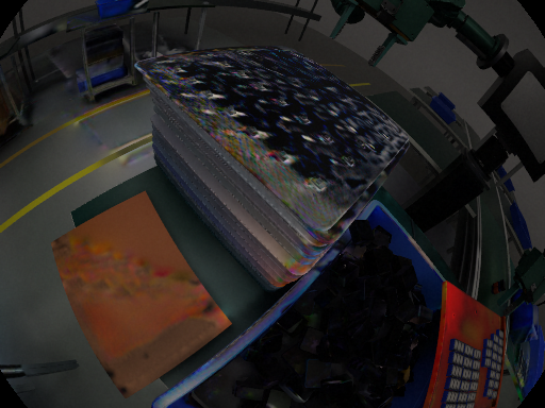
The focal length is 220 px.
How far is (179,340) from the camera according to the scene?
26.4 cm

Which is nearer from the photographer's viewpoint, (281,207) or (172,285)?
(281,207)

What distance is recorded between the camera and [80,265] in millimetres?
261

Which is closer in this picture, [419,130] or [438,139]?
[419,130]

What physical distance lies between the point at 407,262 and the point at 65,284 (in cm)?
59.6

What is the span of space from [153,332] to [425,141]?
4.556ft

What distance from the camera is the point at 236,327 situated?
310 millimetres

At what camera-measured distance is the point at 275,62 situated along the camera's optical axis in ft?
1.14

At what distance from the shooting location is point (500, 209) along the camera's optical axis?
1126 mm

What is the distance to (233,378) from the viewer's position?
25.4 centimetres

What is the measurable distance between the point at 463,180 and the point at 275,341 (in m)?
0.78

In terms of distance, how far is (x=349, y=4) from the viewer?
243mm

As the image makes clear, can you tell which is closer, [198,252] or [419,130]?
[198,252]

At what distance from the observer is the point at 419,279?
0.40 m

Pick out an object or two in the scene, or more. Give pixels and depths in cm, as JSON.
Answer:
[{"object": "orange board", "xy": [155, 285], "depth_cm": 29.6}, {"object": "plastic tray", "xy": [278, 133], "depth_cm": 22.7}, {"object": "orange tray", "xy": [477, 322], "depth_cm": 26.1}]

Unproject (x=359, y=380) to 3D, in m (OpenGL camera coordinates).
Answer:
(0.118, -0.242, -0.215)

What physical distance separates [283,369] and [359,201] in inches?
9.94

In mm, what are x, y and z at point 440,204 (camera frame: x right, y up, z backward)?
(643, -2, -673)
